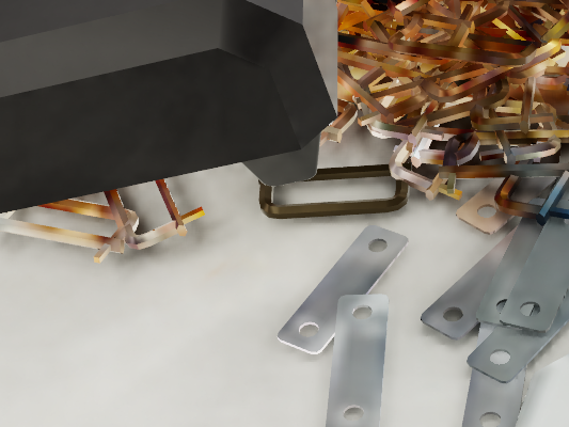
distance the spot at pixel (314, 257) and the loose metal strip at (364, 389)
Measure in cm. Around 4.1 centimetres.
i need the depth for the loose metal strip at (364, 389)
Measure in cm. Around 38.8 centimetres.
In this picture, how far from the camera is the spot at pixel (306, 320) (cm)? Around 40.3 centimetres.
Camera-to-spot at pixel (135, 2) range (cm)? Around 28.2 centimetres.
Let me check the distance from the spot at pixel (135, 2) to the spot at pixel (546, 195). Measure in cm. Around 16.3 centimetres.
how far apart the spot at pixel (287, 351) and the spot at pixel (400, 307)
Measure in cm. Around 2.5 centimetres.
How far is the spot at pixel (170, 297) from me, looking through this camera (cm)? Around 41.6 centimetres.
